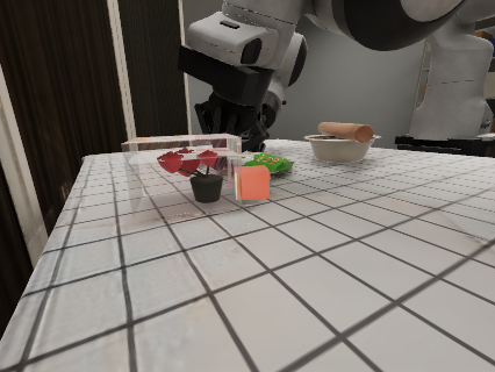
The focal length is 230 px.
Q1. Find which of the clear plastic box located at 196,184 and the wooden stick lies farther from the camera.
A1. The wooden stick.

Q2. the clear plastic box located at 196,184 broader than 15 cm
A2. No.

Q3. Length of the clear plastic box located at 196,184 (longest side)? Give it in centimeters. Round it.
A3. 11 cm.

